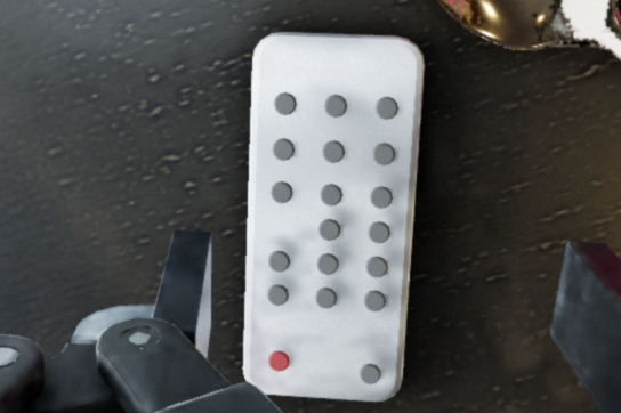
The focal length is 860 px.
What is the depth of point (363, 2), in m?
0.22
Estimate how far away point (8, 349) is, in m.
0.12
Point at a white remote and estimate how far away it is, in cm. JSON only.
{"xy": [304, 172], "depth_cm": 22.4}
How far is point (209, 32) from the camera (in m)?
0.23
